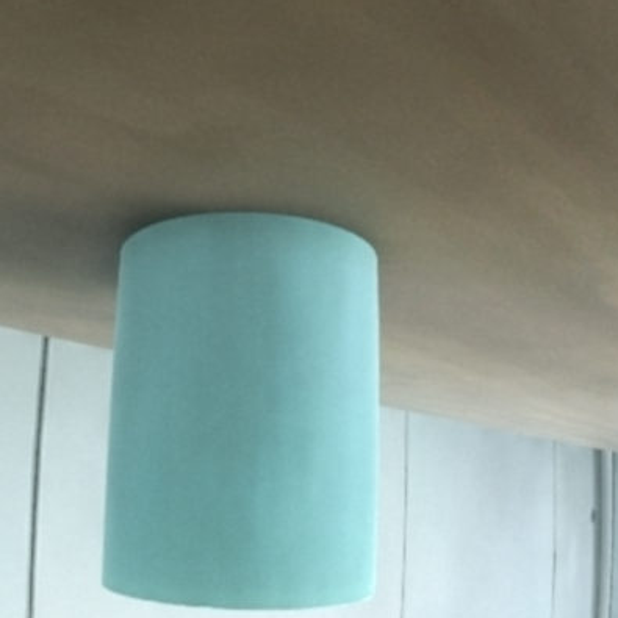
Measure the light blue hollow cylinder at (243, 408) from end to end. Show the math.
Physical size ≈ 7.9 cm
Endpoints: (237, 609), (250, 213)
Size in the image = √((250 - 237)² + (609 - 213)²) = 396 px
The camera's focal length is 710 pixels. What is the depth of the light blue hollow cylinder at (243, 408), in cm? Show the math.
Depth = focal length · physical size / size in the image = 710 · 7.9 / 396 = 14.2 cm
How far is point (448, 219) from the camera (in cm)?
14.4
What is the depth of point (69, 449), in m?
0.358
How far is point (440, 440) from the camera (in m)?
0.683
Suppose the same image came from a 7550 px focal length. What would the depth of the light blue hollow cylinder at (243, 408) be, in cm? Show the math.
Depth = focal length · physical size / size in the image = 7550 · 7.9 / 396 = 150.6 cm
